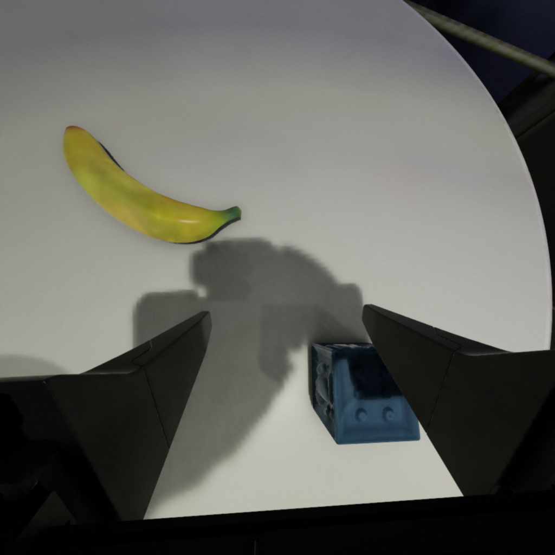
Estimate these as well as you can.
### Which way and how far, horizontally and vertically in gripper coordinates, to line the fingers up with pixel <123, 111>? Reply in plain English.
The in-plane displacement from the gripper axis to pixel <123, 111> amounts to 16.5 centimeters left and 15.2 centimeters up.

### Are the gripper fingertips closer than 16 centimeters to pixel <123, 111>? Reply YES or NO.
NO

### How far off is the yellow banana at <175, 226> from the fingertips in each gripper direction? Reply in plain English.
It's 8.5 centimeters left, 4.1 centimeters up and 7.3 centimeters forward.

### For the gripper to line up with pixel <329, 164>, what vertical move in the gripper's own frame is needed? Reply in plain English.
A correction of 10.0 centimeters up.

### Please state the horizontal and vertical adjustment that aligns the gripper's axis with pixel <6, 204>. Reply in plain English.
24.8 centimeters left and 5.8 centimeters up in the end effector's frame.

